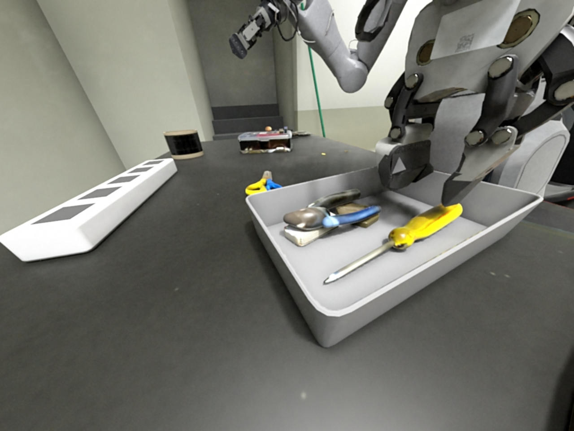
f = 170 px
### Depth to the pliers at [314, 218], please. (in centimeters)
14.6 cm

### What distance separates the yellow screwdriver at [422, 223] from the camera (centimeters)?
14.6 cm

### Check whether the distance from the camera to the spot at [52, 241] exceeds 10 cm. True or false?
true

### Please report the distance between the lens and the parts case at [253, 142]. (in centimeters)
52.0 cm

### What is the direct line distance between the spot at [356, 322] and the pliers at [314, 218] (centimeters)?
8.0 cm

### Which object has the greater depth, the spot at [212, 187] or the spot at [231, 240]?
the spot at [212, 187]

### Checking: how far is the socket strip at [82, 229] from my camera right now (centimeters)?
16.1 cm

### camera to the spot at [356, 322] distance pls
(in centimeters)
8.3 cm

